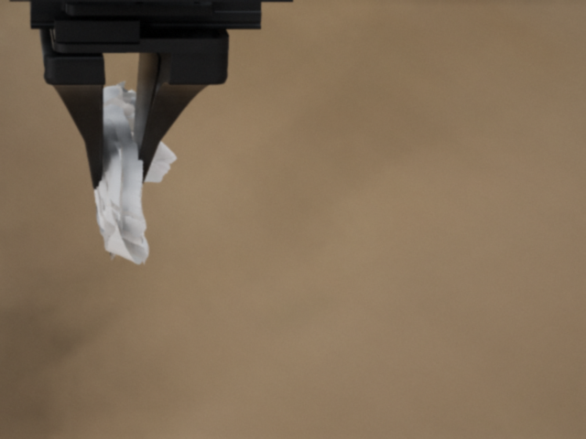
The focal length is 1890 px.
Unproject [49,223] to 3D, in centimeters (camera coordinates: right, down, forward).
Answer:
(-11.6, 0.2, 90.4)

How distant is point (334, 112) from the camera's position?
966 mm

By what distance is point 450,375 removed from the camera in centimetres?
84.0

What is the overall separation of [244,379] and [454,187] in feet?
0.528

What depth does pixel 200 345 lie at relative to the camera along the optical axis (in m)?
0.850

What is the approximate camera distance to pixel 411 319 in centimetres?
86.4

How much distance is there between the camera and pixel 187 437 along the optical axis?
2.665 feet

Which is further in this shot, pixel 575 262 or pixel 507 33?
pixel 507 33

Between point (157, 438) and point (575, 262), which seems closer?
point (157, 438)

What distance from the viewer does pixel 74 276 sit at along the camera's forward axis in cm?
87.9

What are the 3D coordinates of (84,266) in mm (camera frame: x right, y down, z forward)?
(-98, 22, 884)

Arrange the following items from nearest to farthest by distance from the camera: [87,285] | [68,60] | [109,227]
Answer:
[68,60], [109,227], [87,285]

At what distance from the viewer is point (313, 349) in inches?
33.45

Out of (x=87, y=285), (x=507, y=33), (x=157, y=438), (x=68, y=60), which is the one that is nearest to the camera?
(x=68, y=60)

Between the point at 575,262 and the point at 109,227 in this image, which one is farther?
the point at 575,262

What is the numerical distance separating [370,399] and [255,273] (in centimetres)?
9.2

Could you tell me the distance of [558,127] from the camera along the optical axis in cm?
96.1

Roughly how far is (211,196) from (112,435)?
155mm

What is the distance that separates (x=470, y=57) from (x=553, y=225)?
13.0 cm

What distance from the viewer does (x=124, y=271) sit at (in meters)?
0.883

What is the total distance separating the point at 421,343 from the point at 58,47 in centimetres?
27.4

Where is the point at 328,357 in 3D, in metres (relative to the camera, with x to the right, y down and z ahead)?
(0.016, 0.062, 0.847)

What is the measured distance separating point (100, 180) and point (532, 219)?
0.250 m
